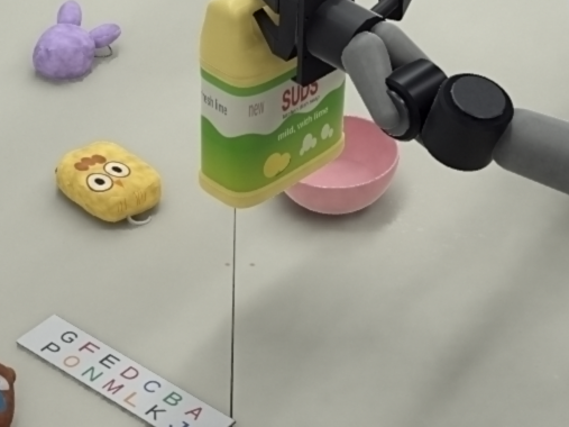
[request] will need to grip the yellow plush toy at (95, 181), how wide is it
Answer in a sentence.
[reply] The yellow plush toy at (95, 181) has a width of 0.11 m.
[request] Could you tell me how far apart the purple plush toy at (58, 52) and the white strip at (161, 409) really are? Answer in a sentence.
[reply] The distance from the purple plush toy at (58, 52) to the white strip at (161, 409) is 0.57 m.
